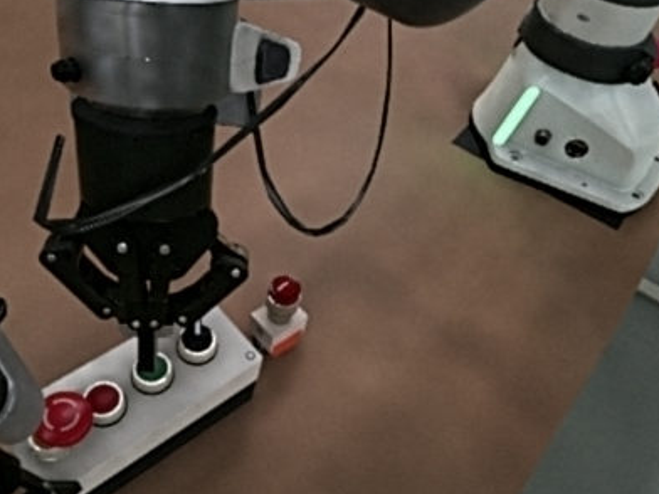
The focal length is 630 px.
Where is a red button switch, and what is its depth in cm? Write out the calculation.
Location: (264, 326)
Endpoints: (263, 305), (302, 331)
Span in the image = √((302 - 263)² + (331 - 305)²) = 47 px
True span ≈ 4.1 cm
Distance = focal length · true span / span in the image = 630 · 4.1 / 47 = 55.0 cm
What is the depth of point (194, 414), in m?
0.453
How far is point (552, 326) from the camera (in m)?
0.588
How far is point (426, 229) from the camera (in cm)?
64.9
